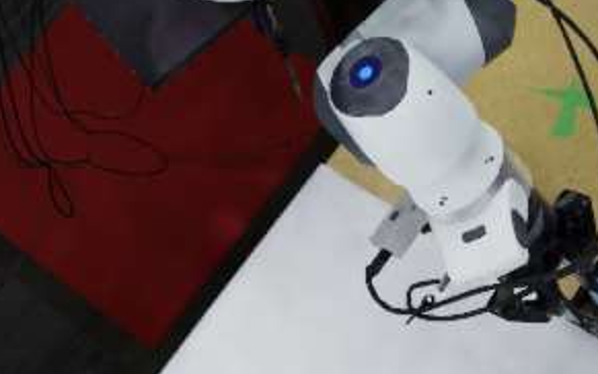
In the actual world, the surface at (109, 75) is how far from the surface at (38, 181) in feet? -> That's roughly 0.8 feet.
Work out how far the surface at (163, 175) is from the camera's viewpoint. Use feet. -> It's roughly 6.9 feet from the lens.
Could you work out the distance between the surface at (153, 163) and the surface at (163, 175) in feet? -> Somewhere around 0.1 feet.
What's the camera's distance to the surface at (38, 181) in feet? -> Approximately 7.1 feet.
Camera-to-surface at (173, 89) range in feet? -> The camera is 7.1 feet from the surface at (173, 89).
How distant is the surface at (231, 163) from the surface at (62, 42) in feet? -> About 1.5 feet, straight-line.
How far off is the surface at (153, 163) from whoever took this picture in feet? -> Looks like 7.0 feet.
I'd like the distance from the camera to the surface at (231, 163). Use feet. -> Around 6.9 feet.
